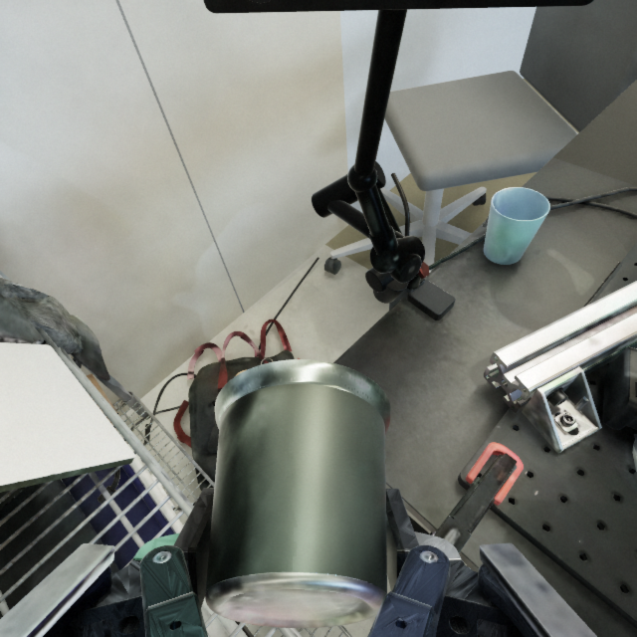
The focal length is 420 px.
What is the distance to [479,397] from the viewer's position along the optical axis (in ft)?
1.181

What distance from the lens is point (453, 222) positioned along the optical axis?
5.157ft

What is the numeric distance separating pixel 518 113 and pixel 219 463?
123.5 cm

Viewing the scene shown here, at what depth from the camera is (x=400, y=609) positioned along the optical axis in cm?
9.5

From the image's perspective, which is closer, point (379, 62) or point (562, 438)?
point (379, 62)

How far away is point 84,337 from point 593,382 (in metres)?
0.609

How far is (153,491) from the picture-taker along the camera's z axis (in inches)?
31.18

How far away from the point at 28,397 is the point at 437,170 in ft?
2.994

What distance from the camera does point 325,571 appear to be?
0.112 m

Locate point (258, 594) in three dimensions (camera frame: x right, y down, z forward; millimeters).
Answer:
(-17, 80, 121)

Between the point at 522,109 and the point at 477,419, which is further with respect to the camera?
the point at 522,109

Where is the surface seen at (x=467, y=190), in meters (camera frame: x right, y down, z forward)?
(0.599, -0.515, 1.674)

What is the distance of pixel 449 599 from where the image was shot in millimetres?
111

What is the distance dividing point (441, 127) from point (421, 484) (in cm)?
101.1

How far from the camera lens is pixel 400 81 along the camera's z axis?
1403 millimetres

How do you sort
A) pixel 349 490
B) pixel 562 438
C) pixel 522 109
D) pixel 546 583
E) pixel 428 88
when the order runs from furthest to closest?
1. pixel 428 88
2. pixel 522 109
3. pixel 562 438
4. pixel 349 490
5. pixel 546 583

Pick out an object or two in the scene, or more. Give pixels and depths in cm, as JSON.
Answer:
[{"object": "light blue cup", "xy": [510, 236], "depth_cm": 40.8}, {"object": "metallic container", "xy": [290, 435], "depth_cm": 13.6}]

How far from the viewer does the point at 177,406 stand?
1.218m
